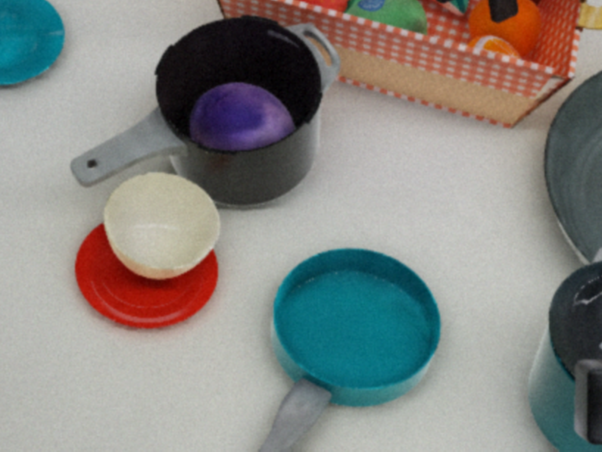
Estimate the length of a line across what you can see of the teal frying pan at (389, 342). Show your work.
True span ≈ 11.0 cm
Edges: (272, 346), (429, 362)
Span in the image = sqrt((429 - 272)^2 + (362 - 346)^2) = 158 px
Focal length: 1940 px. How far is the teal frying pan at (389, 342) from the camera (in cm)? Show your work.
Distance = focal length * true span / span in the image = 1940 * 11.0 / 158 = 135.1 cm
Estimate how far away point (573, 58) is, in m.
1.40
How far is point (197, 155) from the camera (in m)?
1.32
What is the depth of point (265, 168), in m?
1.33
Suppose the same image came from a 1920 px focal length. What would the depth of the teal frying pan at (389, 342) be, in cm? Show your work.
Distance = focal length * true span / span in the image = 1920 * 11.0 / 158 = 133.7 cm
